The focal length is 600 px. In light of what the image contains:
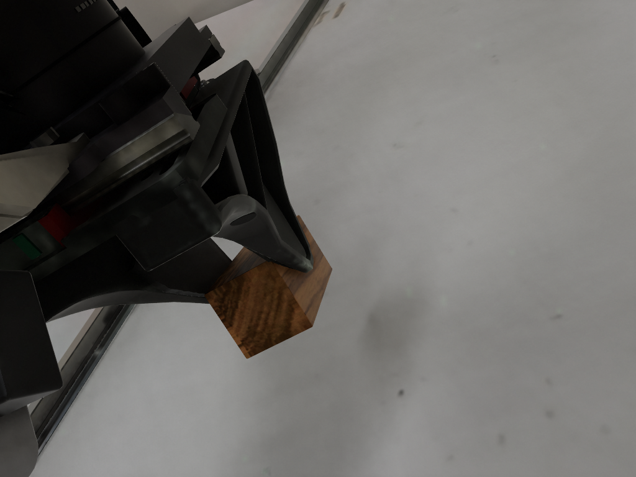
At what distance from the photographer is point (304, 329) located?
0.214 metres

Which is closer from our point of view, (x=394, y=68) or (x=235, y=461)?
(x=235, y=461)

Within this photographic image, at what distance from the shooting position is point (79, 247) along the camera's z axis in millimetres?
126

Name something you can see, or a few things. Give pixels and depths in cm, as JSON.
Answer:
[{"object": "wood block", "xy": [266, 313], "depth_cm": 21.4}]

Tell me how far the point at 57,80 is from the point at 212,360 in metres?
0.224

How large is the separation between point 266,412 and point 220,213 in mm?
187

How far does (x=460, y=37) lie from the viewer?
1.464ft

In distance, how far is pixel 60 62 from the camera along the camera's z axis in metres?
0.136

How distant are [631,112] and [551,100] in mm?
48

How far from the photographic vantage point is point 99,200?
0.142 metres

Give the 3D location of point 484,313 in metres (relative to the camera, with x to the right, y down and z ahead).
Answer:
(0.074, 0.033, 0.267)

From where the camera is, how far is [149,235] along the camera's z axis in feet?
0.408

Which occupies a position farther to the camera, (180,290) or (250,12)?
(250,12)

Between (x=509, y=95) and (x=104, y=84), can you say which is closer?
(x=104, y=84)

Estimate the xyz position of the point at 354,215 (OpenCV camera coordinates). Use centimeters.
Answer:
(2.2, -1.4, 36.1)

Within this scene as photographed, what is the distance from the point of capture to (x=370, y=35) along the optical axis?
527 mm

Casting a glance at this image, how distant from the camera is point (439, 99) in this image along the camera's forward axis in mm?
403

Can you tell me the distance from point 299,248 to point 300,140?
239 mm
